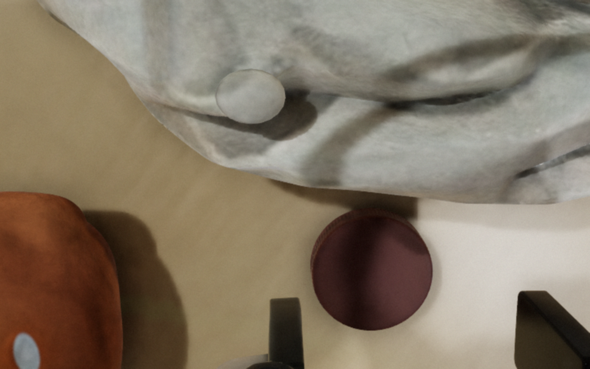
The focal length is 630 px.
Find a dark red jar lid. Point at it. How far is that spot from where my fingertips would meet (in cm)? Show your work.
Where the fingertips would meet: pixel (403, 323), depth ≈ 16.8 cm
Dark red jar lid: pixel (369, 286), depth ≈ 21.1 cm
Forward = object depth - fingertip depth = 21.1 - 16.8 = 4.3 cm
Right of the fingertips ≈ -0.4 cm
Down from the fingertips ≈ -0.3 cm
Total distance = √(forward² + right² + down²) = √(4.3² + (-0.4)² + (-0.3)²) = 4.3 cm
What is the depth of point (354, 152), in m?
0.160
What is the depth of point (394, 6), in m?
0.158
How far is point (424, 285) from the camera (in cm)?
21.1
